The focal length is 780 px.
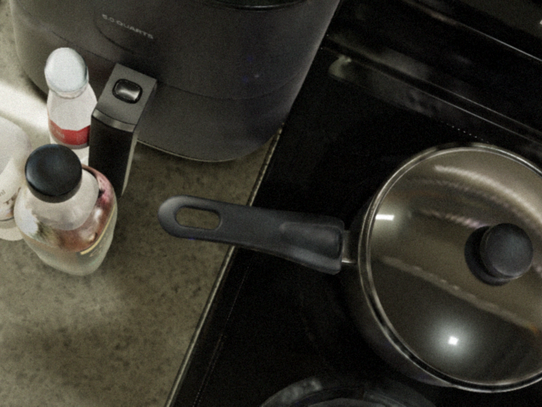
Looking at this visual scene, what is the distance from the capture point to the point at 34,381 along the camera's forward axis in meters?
0.66

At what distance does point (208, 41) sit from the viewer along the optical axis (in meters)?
0.51

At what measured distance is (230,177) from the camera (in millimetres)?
742

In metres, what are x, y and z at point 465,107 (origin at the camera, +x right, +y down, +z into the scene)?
(0.184, -0.091, 0.738)

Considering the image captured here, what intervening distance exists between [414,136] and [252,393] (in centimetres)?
28.0

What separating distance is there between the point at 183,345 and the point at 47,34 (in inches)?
11.35

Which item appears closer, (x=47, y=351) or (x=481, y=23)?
(x=481, y=23)

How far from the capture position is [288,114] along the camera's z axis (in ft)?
2.33

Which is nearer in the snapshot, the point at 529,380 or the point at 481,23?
the point at 529,380

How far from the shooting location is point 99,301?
690 millimetres

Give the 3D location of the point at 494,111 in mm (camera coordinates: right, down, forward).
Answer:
(210, -86, 733)

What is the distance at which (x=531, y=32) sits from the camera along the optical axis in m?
0.60

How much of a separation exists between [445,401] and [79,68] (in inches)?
16.11

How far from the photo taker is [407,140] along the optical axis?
28.78 inches

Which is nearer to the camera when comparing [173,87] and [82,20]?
[82,20]

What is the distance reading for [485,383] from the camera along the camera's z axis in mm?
578

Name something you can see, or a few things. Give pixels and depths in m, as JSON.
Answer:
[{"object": "glass lid", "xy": [478, 310], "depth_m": 0.575}]

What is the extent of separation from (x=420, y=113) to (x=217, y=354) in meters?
0.29
